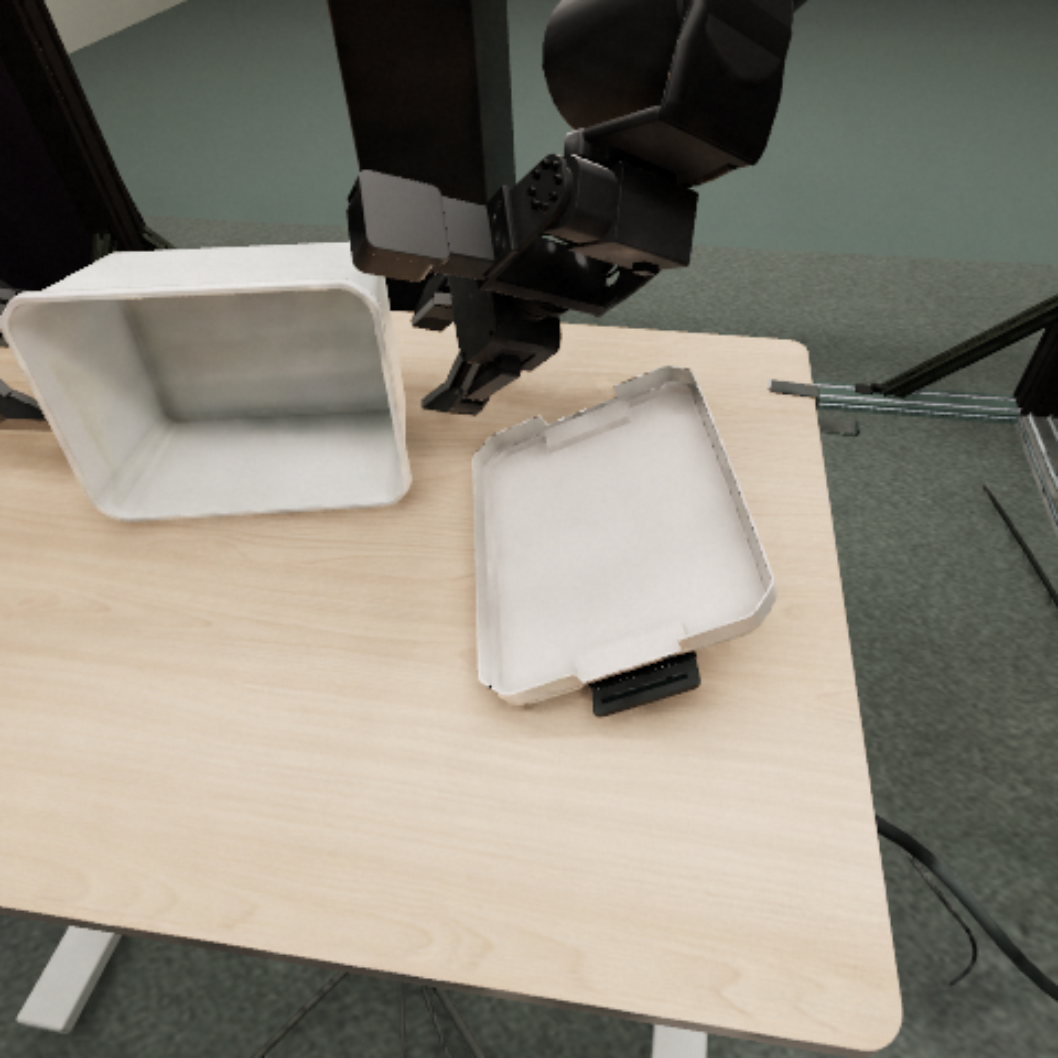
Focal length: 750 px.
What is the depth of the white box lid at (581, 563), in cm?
49.4
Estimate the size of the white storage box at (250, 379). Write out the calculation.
Physical size ≈ 24.7 cm
Endpoints: (33, 393), (400, 370)
Size in pixels = √((400 - 33)² + (393 - 370)²) = 368 px
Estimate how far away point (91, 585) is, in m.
0.531
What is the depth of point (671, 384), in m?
0.579
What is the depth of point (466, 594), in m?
0.523
